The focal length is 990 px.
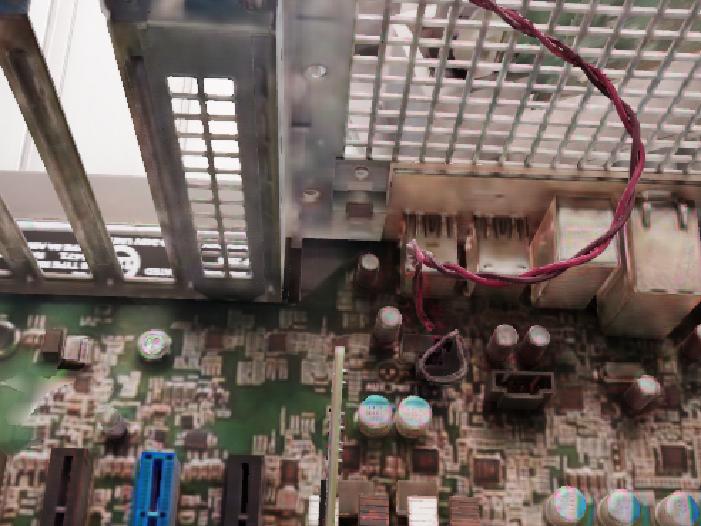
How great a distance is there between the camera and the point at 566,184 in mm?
235

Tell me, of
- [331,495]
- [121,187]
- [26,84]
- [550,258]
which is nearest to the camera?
[331,495]

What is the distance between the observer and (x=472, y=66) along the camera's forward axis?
0.20 meters

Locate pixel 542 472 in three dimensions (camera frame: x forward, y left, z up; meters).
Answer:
(0.239, -0.046, -0.051)

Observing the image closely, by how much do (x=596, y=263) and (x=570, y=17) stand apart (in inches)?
2.50

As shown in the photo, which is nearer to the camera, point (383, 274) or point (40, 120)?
point (40, 120)

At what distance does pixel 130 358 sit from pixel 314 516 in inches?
2.58

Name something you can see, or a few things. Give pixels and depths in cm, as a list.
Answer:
- green ram module [334, 463]: 14.7 cm

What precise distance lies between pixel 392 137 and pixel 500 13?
0.441ft

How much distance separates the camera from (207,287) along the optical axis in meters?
0.25

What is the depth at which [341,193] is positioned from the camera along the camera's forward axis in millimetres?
240

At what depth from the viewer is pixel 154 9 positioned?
0.16 m

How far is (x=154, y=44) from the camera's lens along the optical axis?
0.16 m

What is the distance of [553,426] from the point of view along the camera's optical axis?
244mm

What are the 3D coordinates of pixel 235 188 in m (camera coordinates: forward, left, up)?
(0.202, 0.024, 0.015)

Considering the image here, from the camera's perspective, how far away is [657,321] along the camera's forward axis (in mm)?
245

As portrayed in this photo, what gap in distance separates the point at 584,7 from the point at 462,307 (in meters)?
0.10
